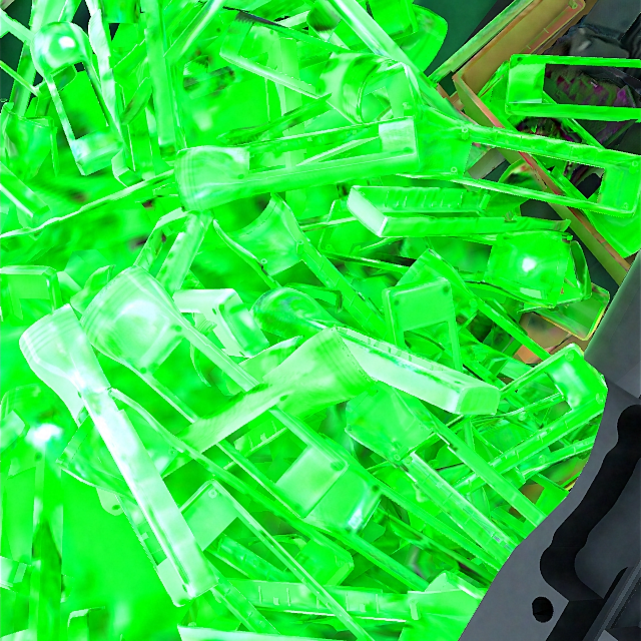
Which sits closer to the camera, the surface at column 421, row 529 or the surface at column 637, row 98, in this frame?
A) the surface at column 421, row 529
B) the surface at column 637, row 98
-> A) the surface at column 421, row 529
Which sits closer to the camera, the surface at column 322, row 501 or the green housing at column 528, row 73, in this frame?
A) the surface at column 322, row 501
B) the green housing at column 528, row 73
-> A) the surface at column 322, row 501
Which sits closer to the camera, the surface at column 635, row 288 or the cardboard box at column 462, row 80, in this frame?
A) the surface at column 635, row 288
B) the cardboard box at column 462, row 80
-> A) the surface at column 635, row 288
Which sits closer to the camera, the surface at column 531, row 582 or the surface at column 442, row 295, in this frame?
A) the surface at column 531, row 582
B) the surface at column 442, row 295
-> A) the surface at column 531, row 582
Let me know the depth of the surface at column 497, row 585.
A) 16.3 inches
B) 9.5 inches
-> B) 9.5 inches
